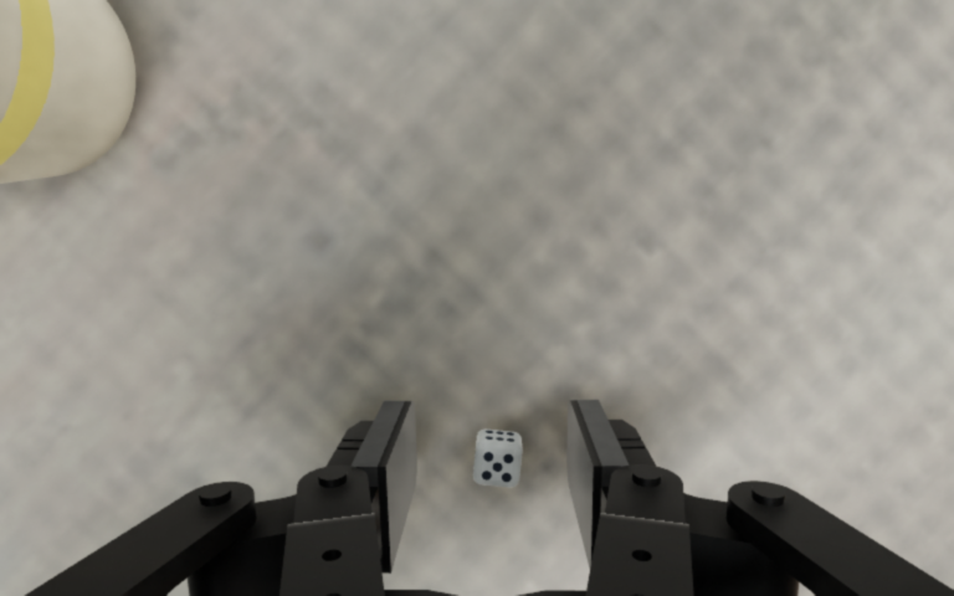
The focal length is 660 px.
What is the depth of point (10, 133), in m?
0.116
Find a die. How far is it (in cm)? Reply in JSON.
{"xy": [498, 467], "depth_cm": 15.6}
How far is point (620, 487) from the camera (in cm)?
11.1
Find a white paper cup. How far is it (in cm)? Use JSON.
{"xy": [101, 52], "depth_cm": 13.8}
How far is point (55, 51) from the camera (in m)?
0.120
